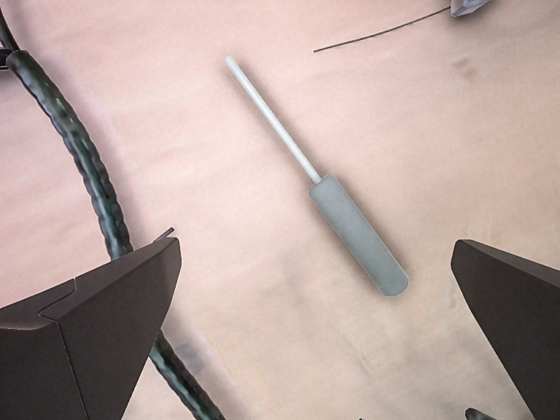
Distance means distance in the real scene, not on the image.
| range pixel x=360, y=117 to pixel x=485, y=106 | 7 centimetres |
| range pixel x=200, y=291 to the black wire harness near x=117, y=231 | 5 centimetres |
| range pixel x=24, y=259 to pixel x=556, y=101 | 30 centimetres |
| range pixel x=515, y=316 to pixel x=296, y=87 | 14 centimetres |
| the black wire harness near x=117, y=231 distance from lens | 17 centimetres |
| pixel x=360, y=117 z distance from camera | 18 centimetres |
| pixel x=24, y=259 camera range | 18 centimetres |
